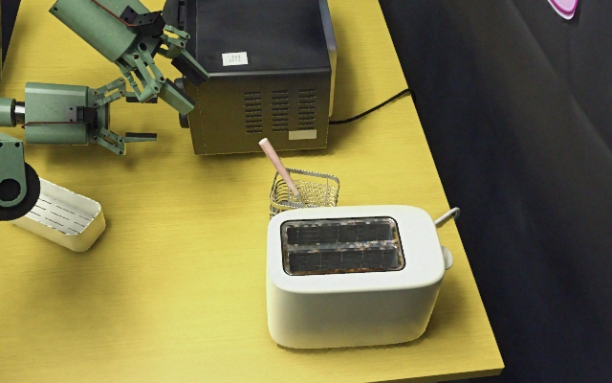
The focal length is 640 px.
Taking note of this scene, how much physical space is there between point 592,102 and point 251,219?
53.8cm

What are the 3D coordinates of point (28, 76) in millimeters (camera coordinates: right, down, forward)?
(-541, -224, 1242)

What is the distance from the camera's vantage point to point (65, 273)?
3.154 ft

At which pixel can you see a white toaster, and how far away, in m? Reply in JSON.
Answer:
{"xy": [378, 296], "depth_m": 0.790}

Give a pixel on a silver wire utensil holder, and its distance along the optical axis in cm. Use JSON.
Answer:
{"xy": [314, 206], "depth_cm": 103.4}

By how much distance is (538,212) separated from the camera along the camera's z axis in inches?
43.95

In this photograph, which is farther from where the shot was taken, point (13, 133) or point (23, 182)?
point (13, 133)

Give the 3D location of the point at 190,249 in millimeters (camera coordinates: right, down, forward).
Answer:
(-180, 91, 999)

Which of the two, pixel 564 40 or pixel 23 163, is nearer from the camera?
pixel 23 163

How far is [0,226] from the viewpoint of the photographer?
3.318 feet

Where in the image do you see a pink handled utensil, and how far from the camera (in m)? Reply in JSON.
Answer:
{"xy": [291, 185], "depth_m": 0.969}

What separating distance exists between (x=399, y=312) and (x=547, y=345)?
1.668ft

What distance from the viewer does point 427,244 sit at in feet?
2.689

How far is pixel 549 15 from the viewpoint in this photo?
37.05 inches

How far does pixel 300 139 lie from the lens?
3.573 ft

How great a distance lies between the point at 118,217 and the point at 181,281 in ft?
0.543

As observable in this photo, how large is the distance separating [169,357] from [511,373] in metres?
0.832

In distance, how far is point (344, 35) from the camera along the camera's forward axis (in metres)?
1.368

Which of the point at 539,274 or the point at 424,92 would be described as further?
the point at 424,92

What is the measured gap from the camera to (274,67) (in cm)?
98.5
